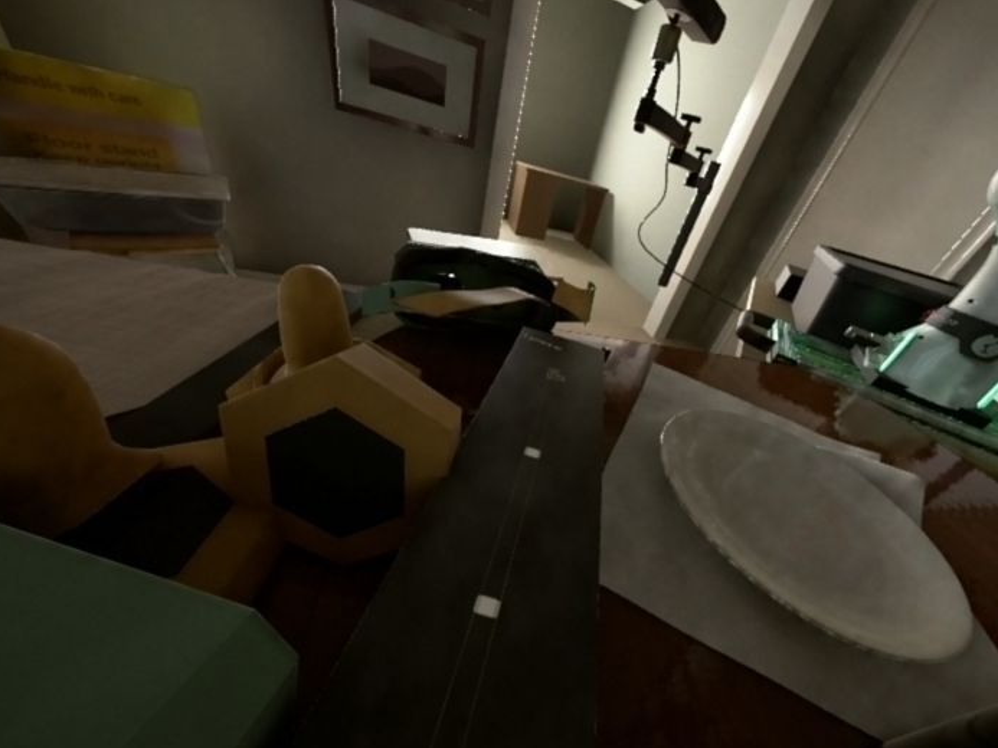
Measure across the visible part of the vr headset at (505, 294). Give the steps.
True size ≈ 17.5 cm
Opposite edges: (388, 282), (591, 303)
Size in pixels = √((591 − 388)² + (303 − 282)²) = 204 px
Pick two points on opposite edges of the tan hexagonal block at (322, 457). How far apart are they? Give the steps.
True size ≈ 10.1 cm
Opposite edges: (278, 524), (388, 359)
Size in pixels = √((388 − 278)² + (524 − 359)²) = 198 px
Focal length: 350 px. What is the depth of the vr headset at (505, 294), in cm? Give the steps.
Depth = focal length × true size / size in pixels = 350 × 17.5 / 204 = 30.0 cm
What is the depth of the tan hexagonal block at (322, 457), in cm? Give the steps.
Depth = focal length × true size / size in pixels = 350 × 10.1 / 198 = 17.9 cm
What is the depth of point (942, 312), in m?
0.61
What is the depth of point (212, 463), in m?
0.19
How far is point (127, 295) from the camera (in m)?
0.34
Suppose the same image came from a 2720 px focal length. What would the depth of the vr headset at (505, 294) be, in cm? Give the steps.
Depth = focal length × true size / size in pixels = 2720 × 17.5 / 204 = 233.3 cm
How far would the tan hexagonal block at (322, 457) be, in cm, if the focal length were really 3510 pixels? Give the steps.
Depth = focal length × true size / size in pixels = 3510 × 10.1 / 198 = 179.0 cm
